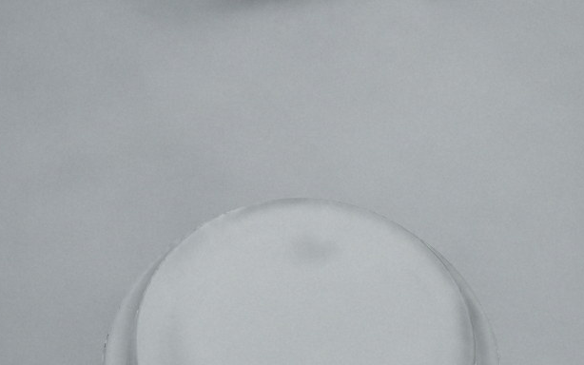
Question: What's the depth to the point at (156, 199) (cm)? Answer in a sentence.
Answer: Seen from the camera, the point at (156, 199) lies at a depth of 37.8 cm.

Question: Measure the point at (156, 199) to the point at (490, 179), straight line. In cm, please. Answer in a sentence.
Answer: The point at (490, 179) lies at a distance from the point at (156, 199) of about 14.7 cm.

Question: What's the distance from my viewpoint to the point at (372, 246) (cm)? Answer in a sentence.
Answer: The point at (372, 246) lies at roughly 20.3 cm from the camera.

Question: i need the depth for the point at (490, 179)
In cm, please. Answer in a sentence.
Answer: Along the camera's viewing axis, the point at (490, 179) is 39.1 cm out.

